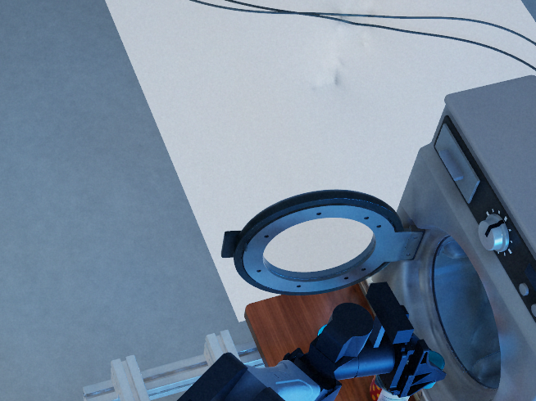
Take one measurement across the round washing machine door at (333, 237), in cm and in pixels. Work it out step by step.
True size ≈ 25.1 cm
Endpoints: (234, 263), (401, 221)
Size in pixels = √((401 − 234)² + (263 − 221)²) = 172 px
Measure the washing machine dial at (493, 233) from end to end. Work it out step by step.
True size ≈ 4.6 cm
Endpoints: (493, 213), (493, 249)
Size in pixels = 249 − 213 = 36 px
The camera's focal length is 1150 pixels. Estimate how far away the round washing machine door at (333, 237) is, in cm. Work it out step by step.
Depth = focal length × true size ÷ size in pixels = 1150 × 25.1 ÷ 172 = 167.8 cm
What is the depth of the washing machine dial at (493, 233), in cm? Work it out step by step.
Depth = focal length × true size ÷ size in pixels = 1150 × 4.6 ÷ 36 = 146.9 cm
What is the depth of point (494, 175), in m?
1.464
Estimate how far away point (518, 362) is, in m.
1.486
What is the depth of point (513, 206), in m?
1.439
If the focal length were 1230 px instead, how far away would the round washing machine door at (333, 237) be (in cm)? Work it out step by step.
Depth = focal length × true size ÷ size in pixels = 1230 × 25.1 ÷ 172 = 179.5 cm
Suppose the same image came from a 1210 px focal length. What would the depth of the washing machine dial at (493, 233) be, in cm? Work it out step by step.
Depth = focal length × true size ÷ size in pixels = 1210 × 4.6 ÷ 36 = 154.6 cm
